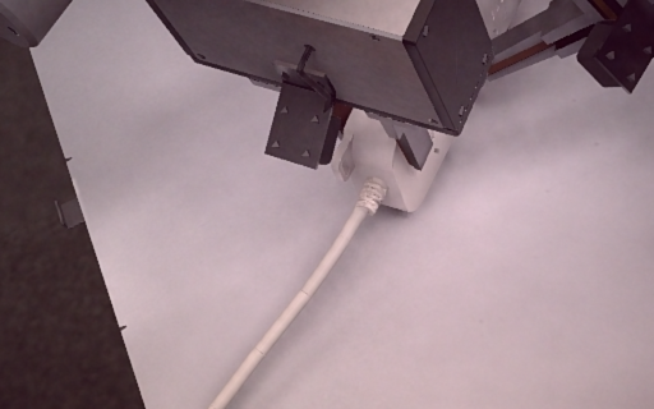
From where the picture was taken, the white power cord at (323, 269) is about 700 mm away.
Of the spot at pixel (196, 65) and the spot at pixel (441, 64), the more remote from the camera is the spot at pixel (196, 65).
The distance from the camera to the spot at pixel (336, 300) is 727 mm.
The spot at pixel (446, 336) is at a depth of 700 mm.
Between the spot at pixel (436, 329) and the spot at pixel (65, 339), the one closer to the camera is the spot at pixel (436, 329).
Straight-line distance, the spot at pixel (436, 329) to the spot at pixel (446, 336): 7 mm.
